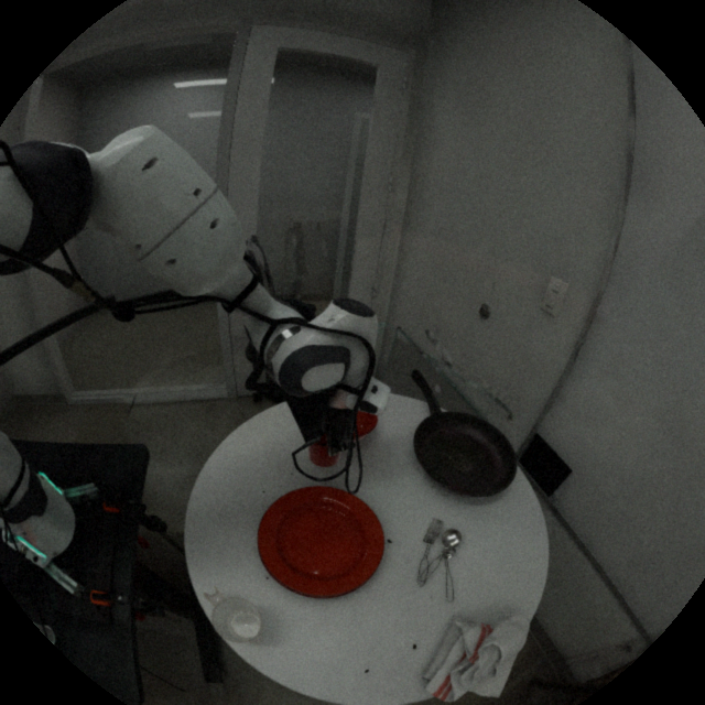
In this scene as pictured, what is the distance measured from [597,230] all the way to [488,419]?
86.6cm

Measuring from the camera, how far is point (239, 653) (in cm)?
27.3

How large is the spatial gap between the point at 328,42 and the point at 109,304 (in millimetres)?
1829

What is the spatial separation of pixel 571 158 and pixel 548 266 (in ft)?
1.317

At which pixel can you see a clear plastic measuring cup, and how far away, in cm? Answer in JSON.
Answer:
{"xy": [243, 620], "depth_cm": 33.3}

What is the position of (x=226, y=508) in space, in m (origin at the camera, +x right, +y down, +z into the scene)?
(-0.285, 0.352, 0.543)

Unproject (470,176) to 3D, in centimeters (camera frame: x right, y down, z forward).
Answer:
(54.2, -80.4, 107.3)

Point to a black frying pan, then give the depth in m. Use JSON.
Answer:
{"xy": [469, 466], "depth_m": 0.730}

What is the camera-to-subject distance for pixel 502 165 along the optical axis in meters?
0.887

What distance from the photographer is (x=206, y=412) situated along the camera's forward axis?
1753 mm

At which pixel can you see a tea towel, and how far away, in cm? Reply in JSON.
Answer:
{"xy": [475, 654], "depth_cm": 24.8}

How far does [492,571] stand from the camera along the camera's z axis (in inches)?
17.96

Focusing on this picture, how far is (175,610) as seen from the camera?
494 mm

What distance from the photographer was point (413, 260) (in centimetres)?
162.8

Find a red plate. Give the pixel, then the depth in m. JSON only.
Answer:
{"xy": [316, 530], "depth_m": 0.524}

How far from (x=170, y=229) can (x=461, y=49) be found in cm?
178.6

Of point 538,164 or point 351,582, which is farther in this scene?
point 538,164

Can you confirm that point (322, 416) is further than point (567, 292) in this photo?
No

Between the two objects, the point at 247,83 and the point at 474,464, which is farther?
the point at 247,83

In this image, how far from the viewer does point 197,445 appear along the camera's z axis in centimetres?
150.2

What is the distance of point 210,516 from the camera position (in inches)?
20.31
